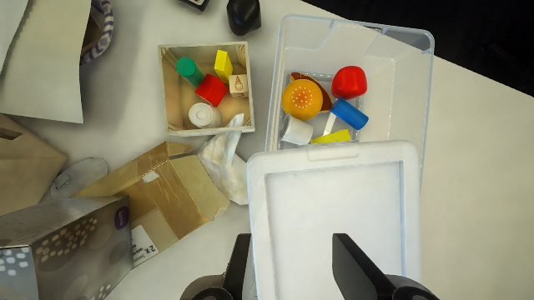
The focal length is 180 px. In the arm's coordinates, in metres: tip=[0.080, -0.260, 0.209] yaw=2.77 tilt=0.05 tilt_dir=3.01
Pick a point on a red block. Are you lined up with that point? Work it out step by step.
Red block: at (217, 87)
Spot straight below the gripper: (272, 192)
Offset right in the image ≈ -0.082 m
Offset up in the image ≈ 0.150 m
Image right, in the arm's axes = (cos(yaw), sin(yaw)) = (cos(2.77), sin(2.77)) = (-0.932, 0.363)
Image up, in the arm's axes = (-sin(yaw), cos(yaw)) = (-0.363, -0.932)
Move = offset right × image right + offset up × image up = -0.082 × (-0.932, 0.363) + 0.150 × (-0.363, -0.932) = (0.022, -0.170) m
Target = tip + move = (0.080, -0.260) + (0.022, -0.170) = (0.102, -0.430) m
Distance to move = √(0.022² + (-0.170)²) = 0.171 m
Lined up (within 0.02 m)? 0.171 ≥ 0.02, so no
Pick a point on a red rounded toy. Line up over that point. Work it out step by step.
Red rounded toy: at (347, 77)
Spot straight below the gripper: (272, 192)
Offset right in the image ≈ 0.127 m
Offset up in the image ≈ 0.162 m
Image right, in the arm's axes = (cos(yaw), sin(yaw)) = (cos(2.77), sin(2.77)) = (-0.932, 0.363)
Image up, in the arm's axes = (-sin(yaw), cos(yaw)) = (-0.363, -0.932)
Move = offset right × image right + offset up × image up = 0.127 × (-0.932, 0.363) + 0.162 × (-0.363, -0.932) = (-0.177, -0.105) m
Target = tip + move = (0.080, -0.260) + (-0.177, -0.105) = (-0.097, -0.365) m
Distance to move = √((-0.177)² + (-0.105)²) = 0.206 m
Lined up already (within 0.02 m)? 0.206 ≥ 0.02, so no
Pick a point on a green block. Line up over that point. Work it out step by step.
Green block: at (192, 77)
Spot straight below the gripper: (272, 192)
Offset right in the image ≈ -0.114 m
Offset up in the image ≈ 0.158 m
Image right, in the arm's axes = (cos(yaw), sin(yaw)) = (cos(2.77), sin(2.77)) = (-0.932, 0.363)
Image up, in the arm's axes = (-sin(yaw), cos(yaw)) = (-0.363, -0.932)
Move = offset right × image right + offset up × image up = -0.114 × (-0.932, 0.363) + 0.158 × (-0.363, -0.932) = (0.049, -0.189) m
Target = tip + move = (0.080, -0.260) + (0.049, -0.189) = (0.129, -0.449) m
Distance to move = √(0.049² + (-0.189)²) = 0.195 m
Lined up already (within 0.02 m)? 0.195 ≥ 0.02, so no
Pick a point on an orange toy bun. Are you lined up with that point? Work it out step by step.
Orange toy bun: at (299, 102)
Spot straight below the gripper: (272, 192)
Offset right in the image ≈ 0.052 m
Offset up in the image ≈ 0.128 m
Image right, in the arm's axes = (cos(yaw), sin(yaw)) = (cos(2.77), sin(2.77)) = (-0.932, 0.363)
Image up, in the arm's axes = (-sin(yaw), cos(yaw)) = (-0.363, -0.932)
Move = offset right × image right + offset up × image up = 0.052 × (-0.932, 0.363) + 0.128 × (-0.363, -0.932) = (-0.095, -0.100) m
Target = tip + move = (0.080, -0.260) + (-0.095, -0.100) = (-0.015, -0.360) m
Distance to move = √((-0.095)² + (-0.100)²) = 0.138 m
Lined up (within 0.02 m)? 0.138 ≥ 0.02, so no
